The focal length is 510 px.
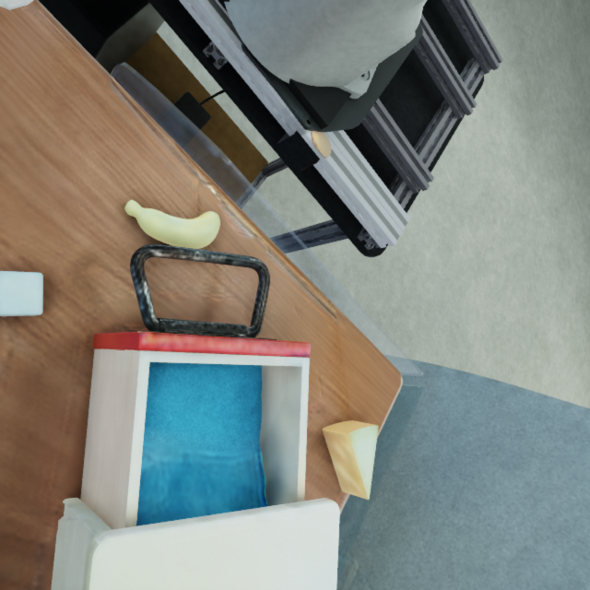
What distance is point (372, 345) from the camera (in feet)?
1.591

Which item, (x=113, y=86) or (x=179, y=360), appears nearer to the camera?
(x=179, y=360)

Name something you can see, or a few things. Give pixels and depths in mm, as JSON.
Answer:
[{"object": "yellow cheese wedge", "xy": [359, 436], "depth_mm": 417}, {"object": "red drawer", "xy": [172, 337], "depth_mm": 275}, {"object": "yellow banana", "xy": [197, 230], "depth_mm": 358}]

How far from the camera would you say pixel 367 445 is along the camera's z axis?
42.2 cm

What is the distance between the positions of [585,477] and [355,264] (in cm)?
96.8

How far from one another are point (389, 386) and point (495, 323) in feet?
4.613

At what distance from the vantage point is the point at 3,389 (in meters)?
0.301

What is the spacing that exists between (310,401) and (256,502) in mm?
115

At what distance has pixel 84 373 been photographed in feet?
1.076

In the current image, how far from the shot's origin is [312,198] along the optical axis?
4.322 feet

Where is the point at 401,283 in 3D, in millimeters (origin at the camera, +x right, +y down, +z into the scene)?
(311, -34, 1494)

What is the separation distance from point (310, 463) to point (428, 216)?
1288mm

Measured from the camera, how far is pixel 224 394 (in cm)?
33.8

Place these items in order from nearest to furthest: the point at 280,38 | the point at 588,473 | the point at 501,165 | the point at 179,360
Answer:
the point at 179,360, the point at 280,38, the point at 588,473, the point at 501,165

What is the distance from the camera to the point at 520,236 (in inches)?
74.73

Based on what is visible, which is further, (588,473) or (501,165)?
(501,165)

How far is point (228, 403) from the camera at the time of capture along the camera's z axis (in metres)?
0.340

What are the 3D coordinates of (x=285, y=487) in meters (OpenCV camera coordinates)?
(-0.006, 0.123, 0.326)
